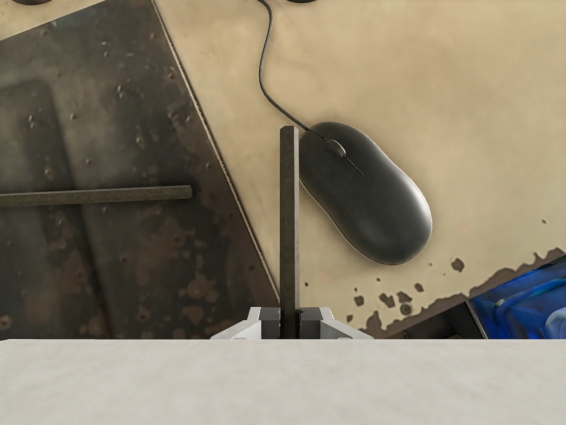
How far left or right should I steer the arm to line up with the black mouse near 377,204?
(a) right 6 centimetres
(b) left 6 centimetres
a
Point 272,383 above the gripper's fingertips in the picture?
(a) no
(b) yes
a
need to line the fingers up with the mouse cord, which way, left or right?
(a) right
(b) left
b
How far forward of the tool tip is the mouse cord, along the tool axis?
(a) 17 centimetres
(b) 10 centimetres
b
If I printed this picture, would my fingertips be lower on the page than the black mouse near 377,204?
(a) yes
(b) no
a
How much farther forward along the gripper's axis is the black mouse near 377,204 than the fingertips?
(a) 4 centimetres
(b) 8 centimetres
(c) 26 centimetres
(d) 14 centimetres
a
